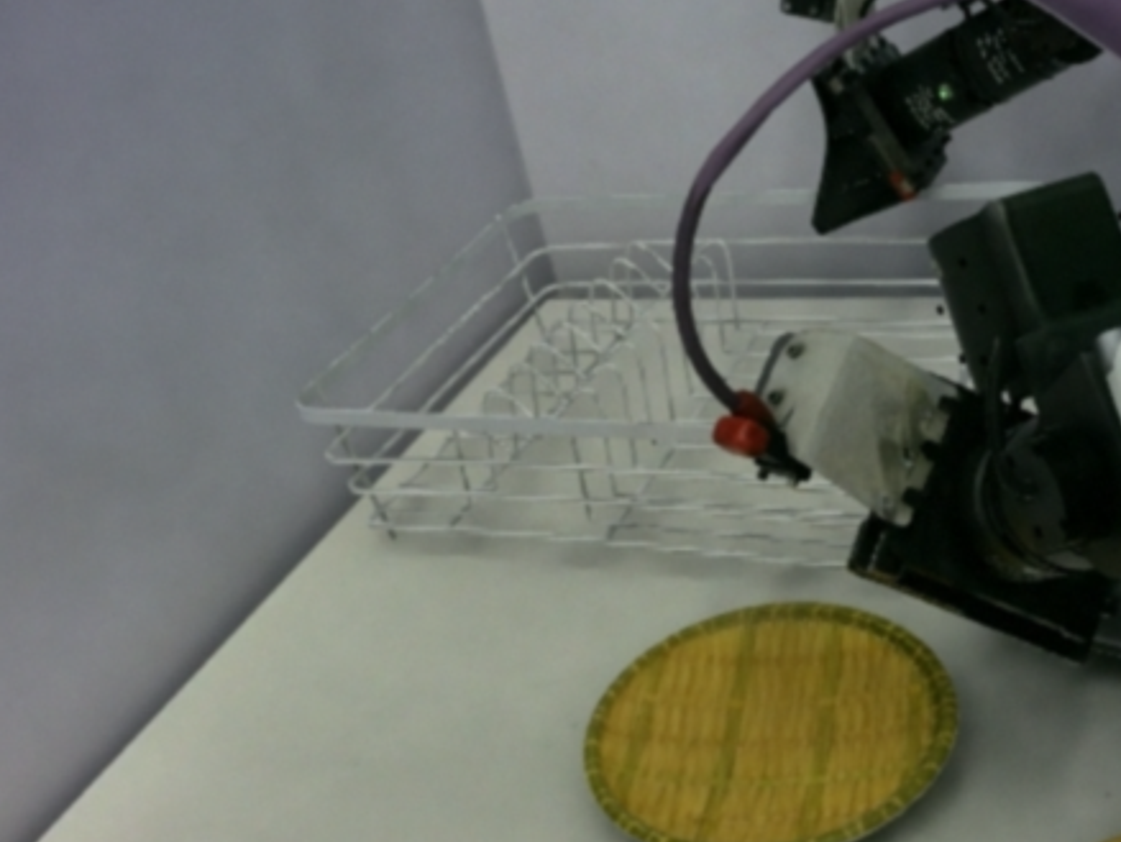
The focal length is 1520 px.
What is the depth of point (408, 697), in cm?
84.5
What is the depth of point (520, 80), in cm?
123.3
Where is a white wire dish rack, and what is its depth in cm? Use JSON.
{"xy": [531, 426], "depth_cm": 84.5}
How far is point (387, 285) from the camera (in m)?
1.097
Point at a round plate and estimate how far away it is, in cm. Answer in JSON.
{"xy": [840, 697], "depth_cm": 75.3}
